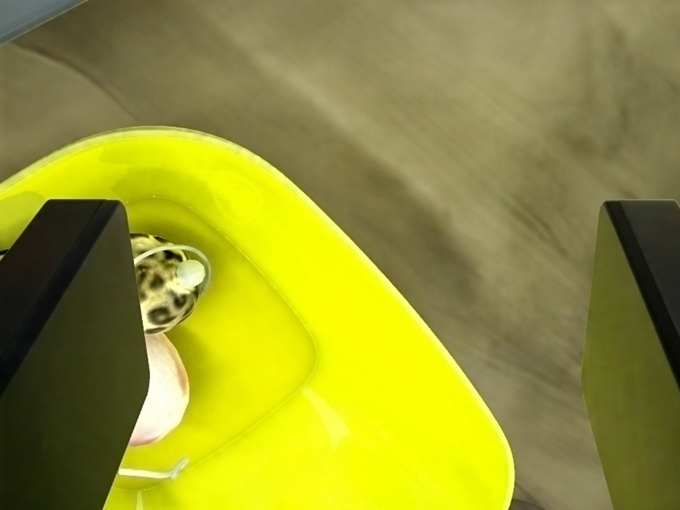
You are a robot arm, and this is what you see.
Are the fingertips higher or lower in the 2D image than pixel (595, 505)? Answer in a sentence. The fingertips are higher in the 2D image.
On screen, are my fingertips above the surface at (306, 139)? No.
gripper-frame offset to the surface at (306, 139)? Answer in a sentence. The gripper should go 3.0 cm left, 7.2 cm down and 22.7 cm forward.
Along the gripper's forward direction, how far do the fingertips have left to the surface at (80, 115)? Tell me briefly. Approximately 21.2 cm.
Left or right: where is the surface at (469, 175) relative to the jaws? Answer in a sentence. I'd say right.
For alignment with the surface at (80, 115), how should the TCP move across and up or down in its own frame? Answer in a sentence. The alignment correction needed for the surface at (80, 115) in the gripper frame is 10.0 cm left and 5.8 cm down.
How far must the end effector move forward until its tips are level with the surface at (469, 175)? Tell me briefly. 24.0 cm more.
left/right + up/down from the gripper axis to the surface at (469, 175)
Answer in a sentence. To center the surface at (469, 175) on the tool axis, the gripper moves 2.7 cm right and 9.1 cm down.
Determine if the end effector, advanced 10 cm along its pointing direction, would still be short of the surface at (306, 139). Yes.
